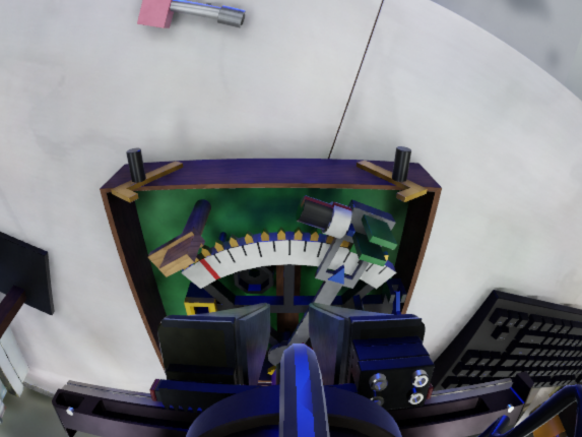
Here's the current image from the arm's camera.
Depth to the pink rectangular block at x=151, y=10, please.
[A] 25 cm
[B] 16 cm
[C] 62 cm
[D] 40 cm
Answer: [B]
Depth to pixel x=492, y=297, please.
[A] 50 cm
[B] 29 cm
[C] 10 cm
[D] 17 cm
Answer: [B]
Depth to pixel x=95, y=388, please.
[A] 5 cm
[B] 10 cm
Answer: [B]
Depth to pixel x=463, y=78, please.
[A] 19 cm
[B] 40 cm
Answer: [A]
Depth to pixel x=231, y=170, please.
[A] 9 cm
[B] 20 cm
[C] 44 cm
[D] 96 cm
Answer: [B]
